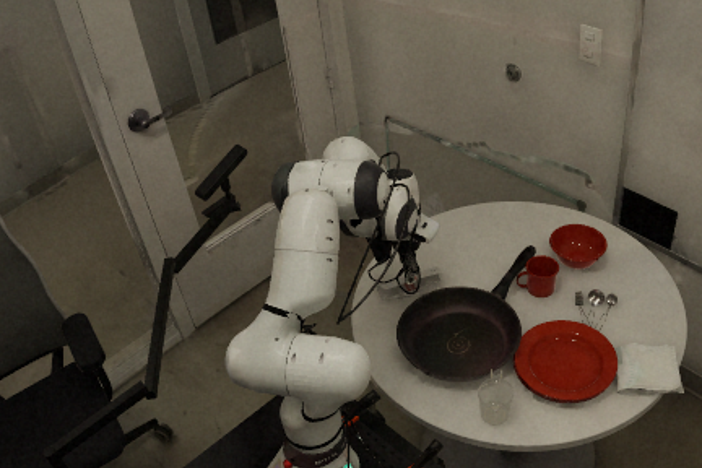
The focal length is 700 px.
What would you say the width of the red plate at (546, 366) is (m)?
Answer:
0.26 m
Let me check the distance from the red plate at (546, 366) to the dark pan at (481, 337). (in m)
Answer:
0.19 m
